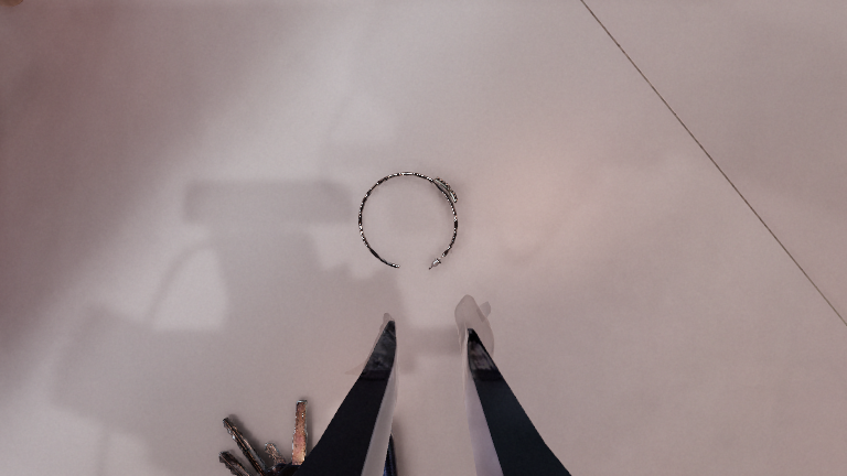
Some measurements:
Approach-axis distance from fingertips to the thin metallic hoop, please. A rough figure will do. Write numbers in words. three inches
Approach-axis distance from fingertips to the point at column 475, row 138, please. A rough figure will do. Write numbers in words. four inches
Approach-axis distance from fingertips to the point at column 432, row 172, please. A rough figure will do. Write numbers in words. four inches
